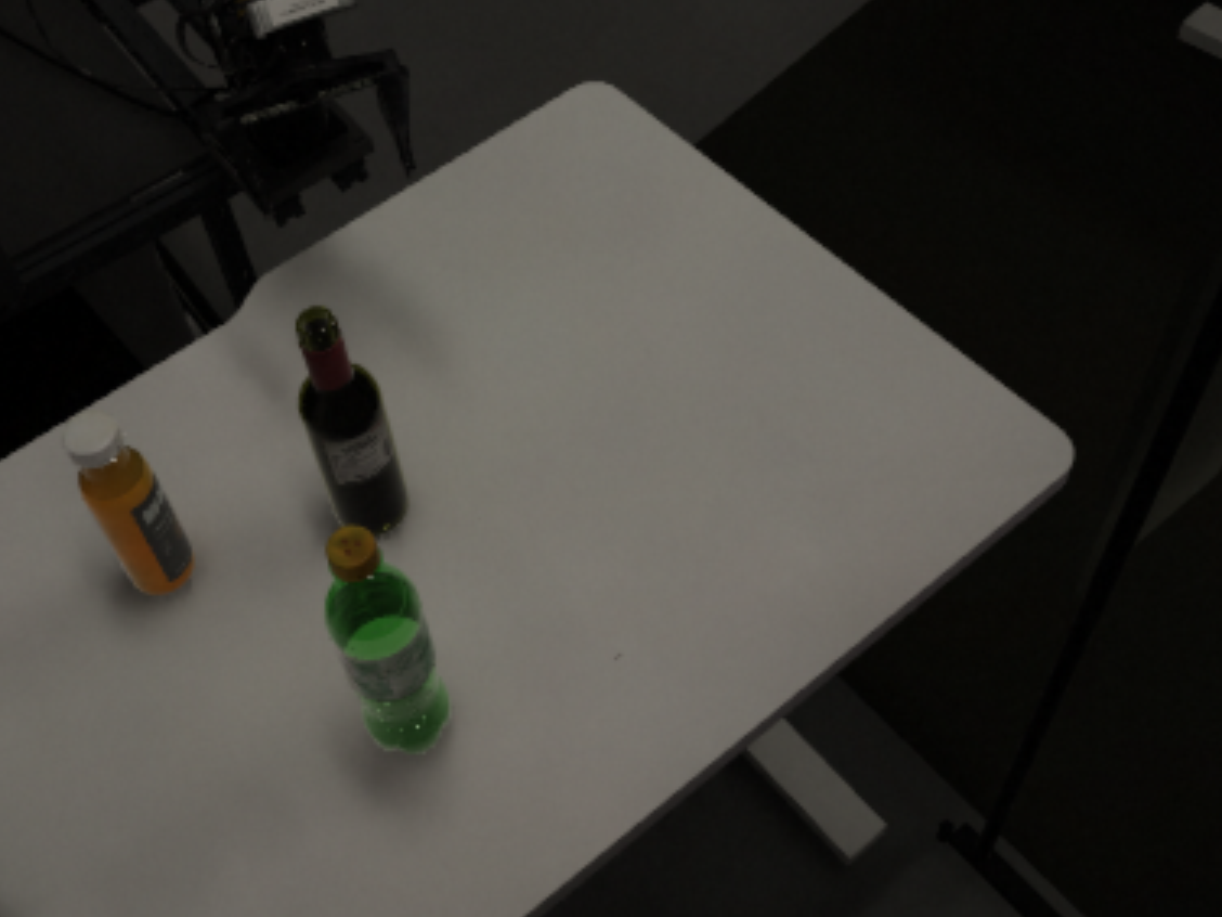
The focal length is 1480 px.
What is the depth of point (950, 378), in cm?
119.9
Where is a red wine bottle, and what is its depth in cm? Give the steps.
Location: (336, 411)
Edge pixels: (306, 434), (386, 407)
Span in the image = sqrt((386 - 306)^2 + (434 - 407)^2) = 84 px
Actual span ≈ 6.0 cm
Depth = focal length * actual span / span in the image = 1480 * 6.0 / 84 = 105.7 cm
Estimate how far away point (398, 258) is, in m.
1.34
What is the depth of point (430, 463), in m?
1.20
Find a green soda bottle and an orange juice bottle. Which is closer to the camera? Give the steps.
Green soda bottle: pixel (404, 691), depth ≈ 96.0 cm
Orange juice bottle: pixel (134, 531), depth ≈ 107.1 cm
Compare the depths: 96.0 < 107.1
Closer to the camera: green soda bottle
